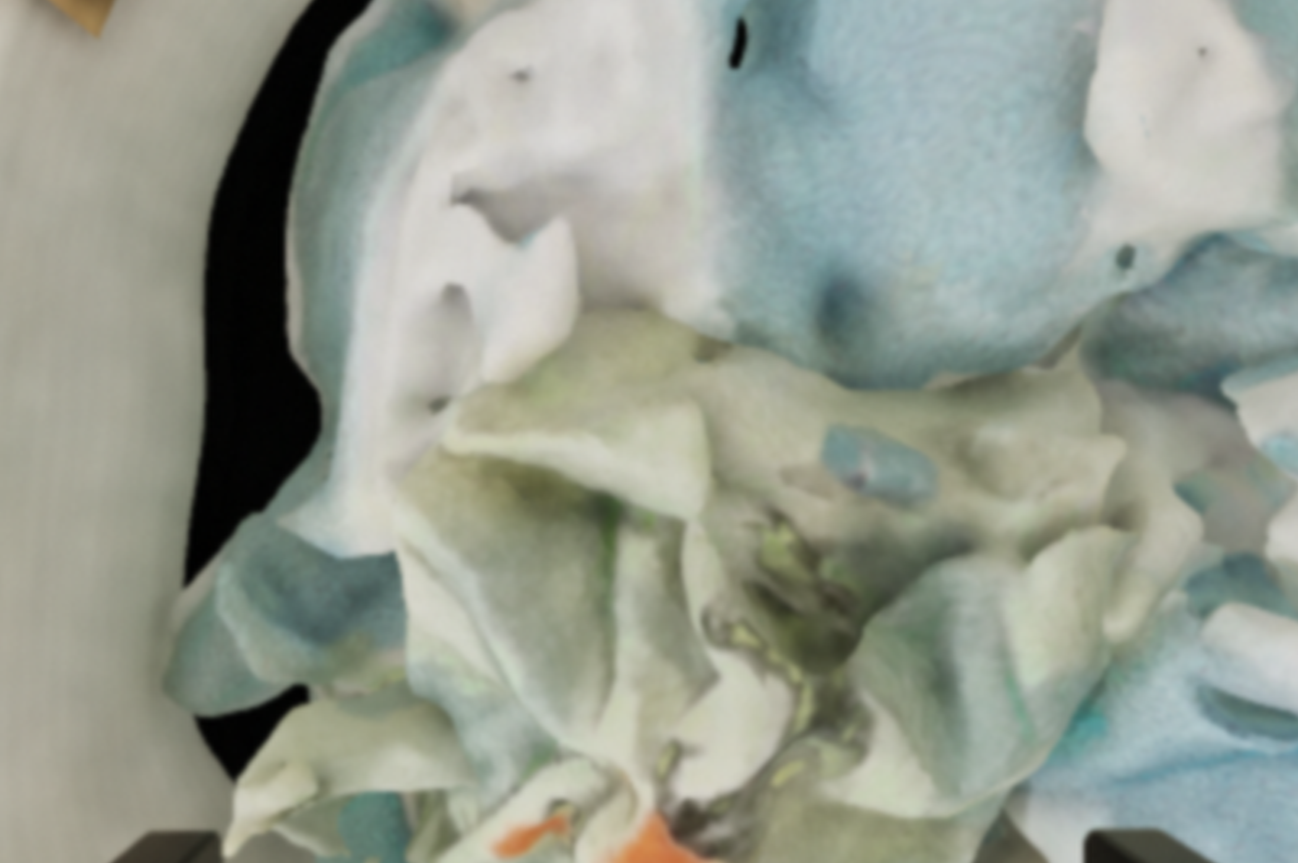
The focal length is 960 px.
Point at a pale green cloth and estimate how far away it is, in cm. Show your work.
Position in the image: (767, 598)
Opposite edges: (393, 525), (1051, 751)
Size in the image = √((1051 - 393)² + (751 - 525)²) = 696 px
Actual size ≈ 14.6 cm
Depth = focal length · actual size / size in the image = 960 · 14.6 / 696 = 20.1 cm
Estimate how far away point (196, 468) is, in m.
0.339
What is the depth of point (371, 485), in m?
0.244
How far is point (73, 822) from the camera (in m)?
0.264
